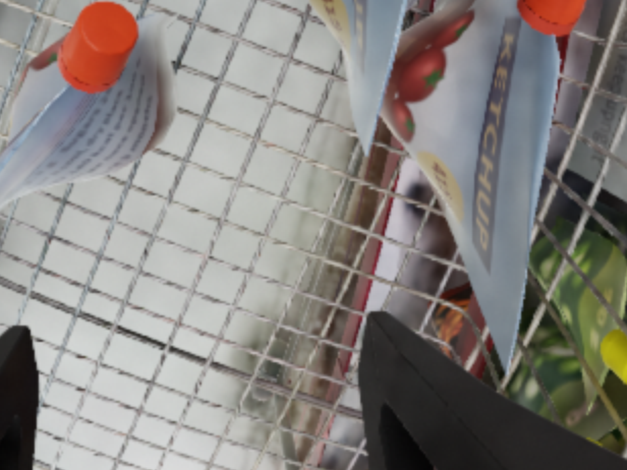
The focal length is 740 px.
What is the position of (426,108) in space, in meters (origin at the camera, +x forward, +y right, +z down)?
(0.273, 0.043, -0.046)

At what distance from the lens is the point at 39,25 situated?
694mm

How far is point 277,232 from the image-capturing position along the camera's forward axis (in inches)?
35.60

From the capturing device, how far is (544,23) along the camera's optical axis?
184 millimetres

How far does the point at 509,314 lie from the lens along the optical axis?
21.6 centimetres

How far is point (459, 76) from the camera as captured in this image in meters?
0.26

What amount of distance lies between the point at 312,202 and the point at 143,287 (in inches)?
9.29

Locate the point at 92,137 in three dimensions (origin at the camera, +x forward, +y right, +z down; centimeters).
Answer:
(25.7, -8.0, -3.5)

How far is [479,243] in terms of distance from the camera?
25.1 cm

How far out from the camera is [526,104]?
20.6 centimetres

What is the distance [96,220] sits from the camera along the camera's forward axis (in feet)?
2.88

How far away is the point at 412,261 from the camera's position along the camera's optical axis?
2.534ft

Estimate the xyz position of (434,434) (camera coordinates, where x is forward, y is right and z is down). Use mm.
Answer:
(87, 15, 24)
